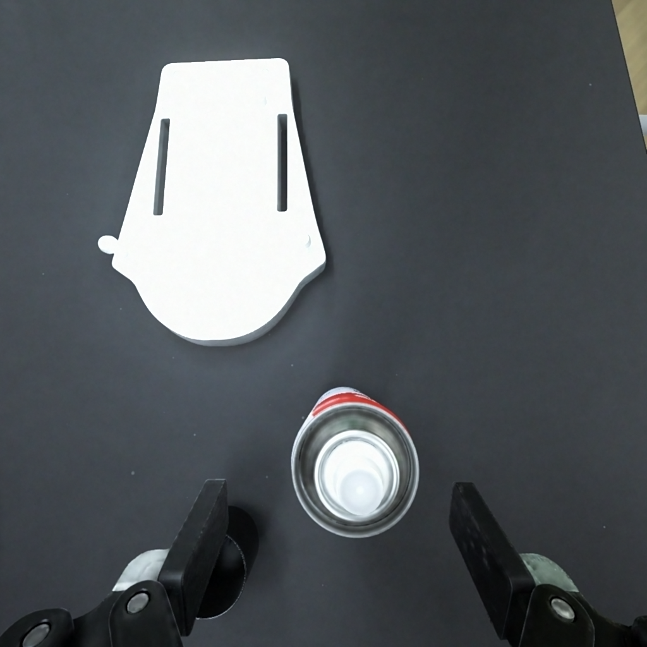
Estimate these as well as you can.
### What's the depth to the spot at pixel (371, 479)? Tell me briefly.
Looking through the camera, the spot at pixel (371, 479) is about 9.8 cm away.

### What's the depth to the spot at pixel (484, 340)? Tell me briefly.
Looking through the camera, the spot at pixel (484, 340) is about 26.9 cm away.

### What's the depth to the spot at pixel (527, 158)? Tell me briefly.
Looking through the camera, the spot at pixel (527, 158) is about 29.6 cm away.

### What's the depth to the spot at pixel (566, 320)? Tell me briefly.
Looking through the camera, the spot at pixel (566, 320) is about 26.9 cm away.

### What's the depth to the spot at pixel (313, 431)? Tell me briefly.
Looking through the camera, the spot at pixel (313, 431) is about 12.6 cm away.

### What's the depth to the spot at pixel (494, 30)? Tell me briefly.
Looking through the camera, the spot at pixel (494, 30) is about 32.1 cm away.

